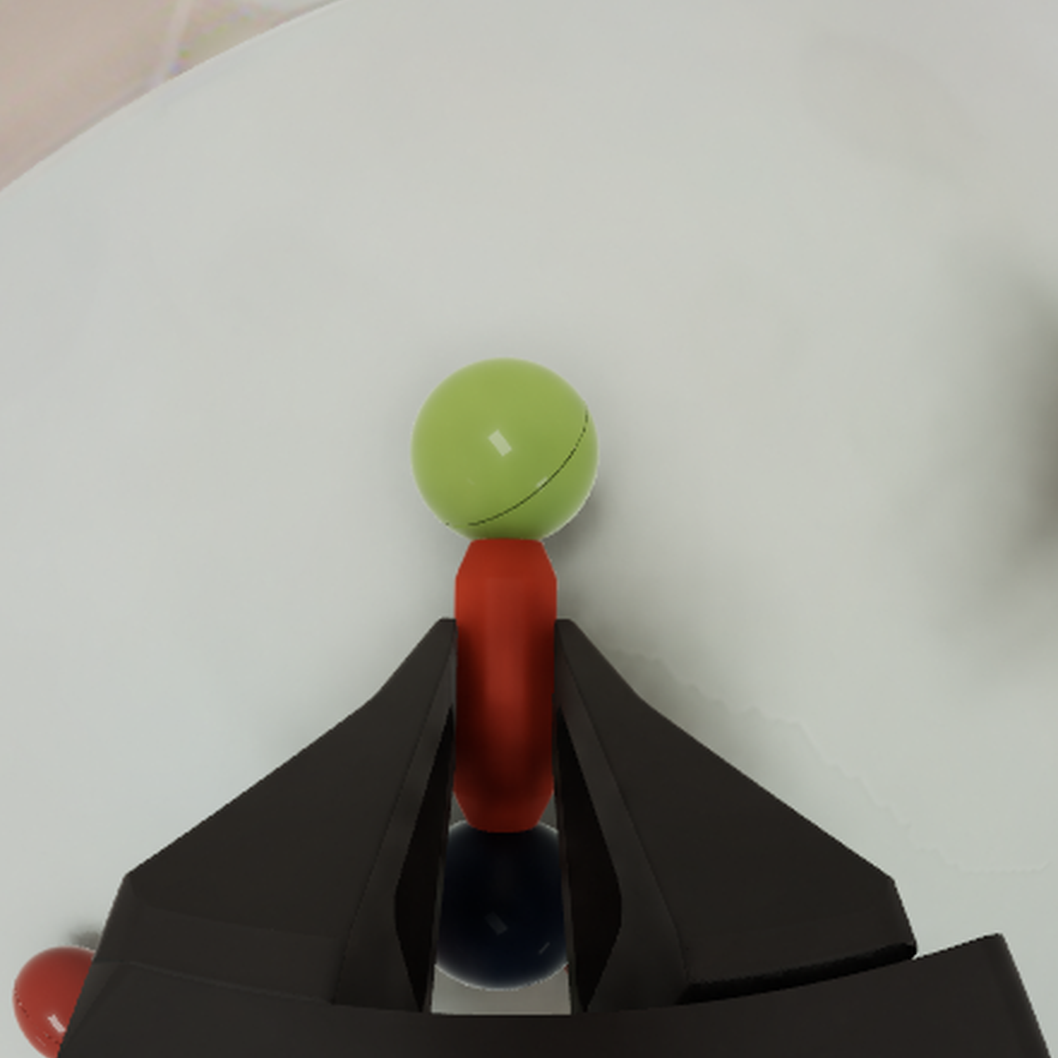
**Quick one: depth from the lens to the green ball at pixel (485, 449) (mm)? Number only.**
106

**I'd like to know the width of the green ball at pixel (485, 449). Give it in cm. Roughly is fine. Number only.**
3

